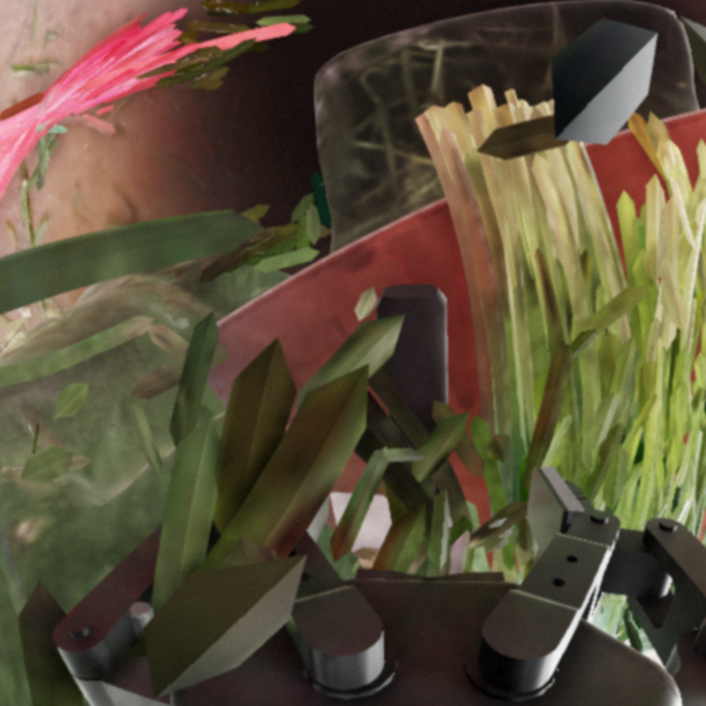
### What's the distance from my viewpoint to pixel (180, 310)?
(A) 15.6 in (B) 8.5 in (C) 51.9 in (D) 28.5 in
A

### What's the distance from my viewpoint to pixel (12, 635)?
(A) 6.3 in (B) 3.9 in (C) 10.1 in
B

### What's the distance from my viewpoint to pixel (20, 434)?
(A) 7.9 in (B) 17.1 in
A

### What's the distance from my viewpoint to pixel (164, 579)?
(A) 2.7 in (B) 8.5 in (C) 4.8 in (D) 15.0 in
A

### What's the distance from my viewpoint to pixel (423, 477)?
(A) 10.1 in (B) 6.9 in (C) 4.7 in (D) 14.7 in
B

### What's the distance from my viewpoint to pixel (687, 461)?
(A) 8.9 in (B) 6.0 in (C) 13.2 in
B

